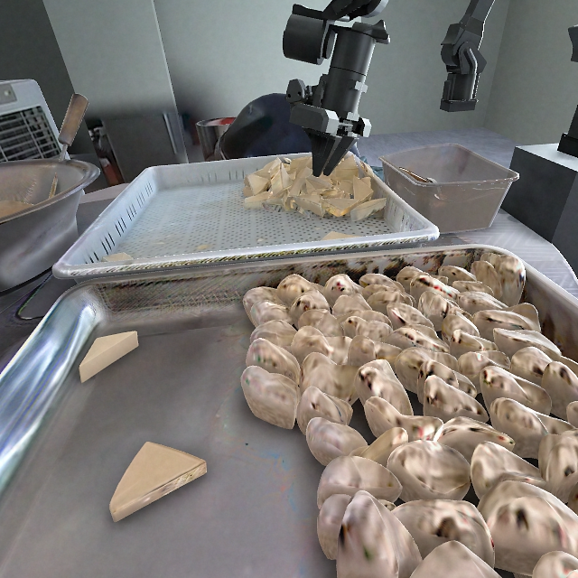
The image puts the surface at (121, 284) at a depth of thirty-nine centimetres.
In this image, the depth of the surface at (144, 475) is roughly twenty-three centimetres.
Relative to the camera, the surface at (225, 184) is deeper than the surface at (151, 471) by fifty-seven centimetres.
